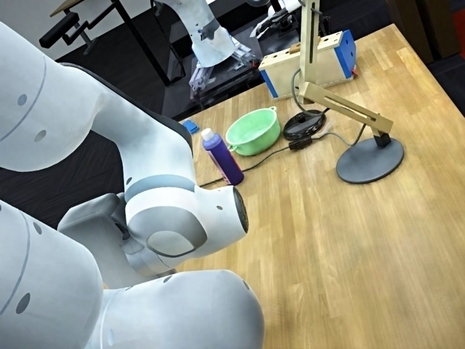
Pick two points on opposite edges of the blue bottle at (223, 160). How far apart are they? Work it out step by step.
Physical size: about 4.9 cm
Opposite edges: (215, 165), (232, 155)
Apparent size = sqrt((232 - 215)^2 + (165 - 155)^2) = 20 px
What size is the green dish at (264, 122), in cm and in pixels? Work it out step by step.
Physical size: about 15.1 cm
Opposite edges: (225, 139), (279, 126)
Apparent size = sqrt((279 - 225)^2 + (139 - 126)^2) = 56 px
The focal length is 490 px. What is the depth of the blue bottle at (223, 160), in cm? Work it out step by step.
Depth = focal length * physical size / apparent size = 490 * 4.9 / 20 = 120.0 cm
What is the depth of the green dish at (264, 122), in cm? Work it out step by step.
Depth = focal length * physical size / apparent size = 490 * 15.1 / 56 = 132.1 cm
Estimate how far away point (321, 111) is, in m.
1.31
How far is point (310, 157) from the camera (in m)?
1.19
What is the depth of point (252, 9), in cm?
222.0
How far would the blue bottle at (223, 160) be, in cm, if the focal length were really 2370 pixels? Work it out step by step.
Depth = focal length * physical size / apparent size = 2370 * 4.9 / 20 = 580.6 cm
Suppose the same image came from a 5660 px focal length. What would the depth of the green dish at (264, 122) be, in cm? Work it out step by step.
Depth = focal length * physical size / apparent size = 5660 * 15.1 / 56 = 1526.2 cm
